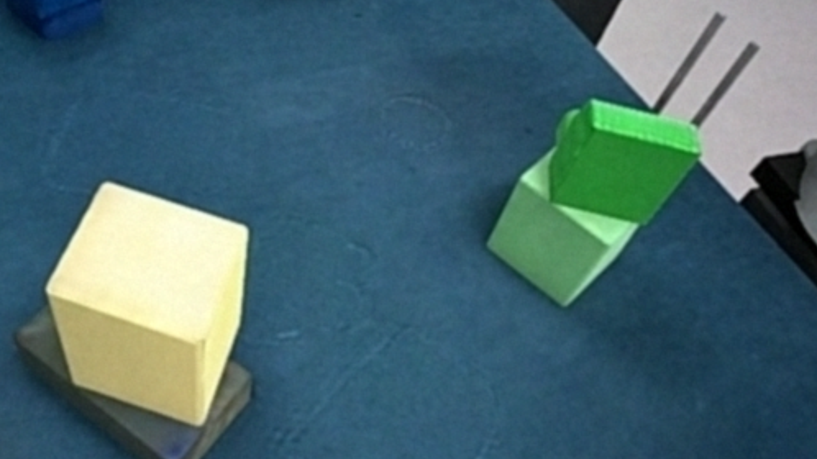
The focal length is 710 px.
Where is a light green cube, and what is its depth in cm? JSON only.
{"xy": [540, 253], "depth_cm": 46.9}
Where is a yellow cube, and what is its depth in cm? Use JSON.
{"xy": [151, 348], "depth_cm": 30.5}
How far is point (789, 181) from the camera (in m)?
0.578
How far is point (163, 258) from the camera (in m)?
0.310
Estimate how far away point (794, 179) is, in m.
0.580
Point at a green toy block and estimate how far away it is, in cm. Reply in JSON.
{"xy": [635, 154], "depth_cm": 39.8}
